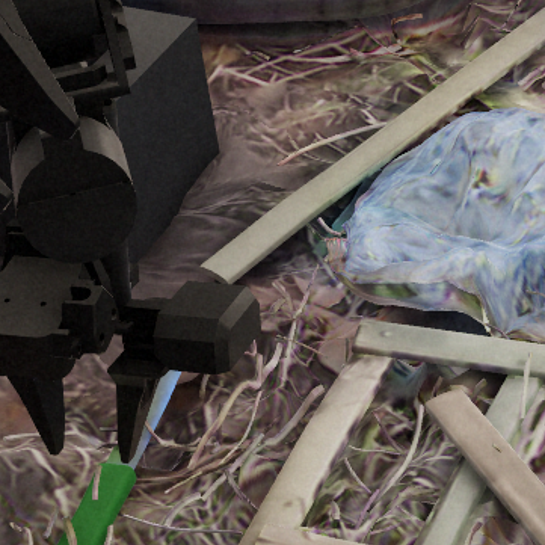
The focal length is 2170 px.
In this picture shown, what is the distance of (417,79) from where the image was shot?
60.37 inches

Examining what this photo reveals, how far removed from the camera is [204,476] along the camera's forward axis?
4.064 ft

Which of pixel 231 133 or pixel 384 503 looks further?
pixel 231 133

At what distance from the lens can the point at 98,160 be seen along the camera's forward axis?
1.020 meters

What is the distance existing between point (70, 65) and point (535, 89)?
0.481 m

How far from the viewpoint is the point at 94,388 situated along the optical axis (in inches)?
52.81

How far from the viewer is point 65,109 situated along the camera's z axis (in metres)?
0.777

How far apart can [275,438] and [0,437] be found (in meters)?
0.172

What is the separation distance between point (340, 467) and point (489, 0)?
500 mm

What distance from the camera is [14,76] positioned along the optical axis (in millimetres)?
779

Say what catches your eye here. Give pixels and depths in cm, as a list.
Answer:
- flat beige strip (468,420): 118.4 cm
- long flat strip (278,221): 141.6 cm

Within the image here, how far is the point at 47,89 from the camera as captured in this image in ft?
2.544

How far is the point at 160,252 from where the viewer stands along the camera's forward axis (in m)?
1.450

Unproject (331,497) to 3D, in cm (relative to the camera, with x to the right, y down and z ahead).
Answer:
(3.3, 12.5, 120.5)

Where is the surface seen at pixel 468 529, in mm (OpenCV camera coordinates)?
(103, 135, 1148)

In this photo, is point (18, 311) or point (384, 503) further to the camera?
point (384, 503)

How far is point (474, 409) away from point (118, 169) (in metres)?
0.278
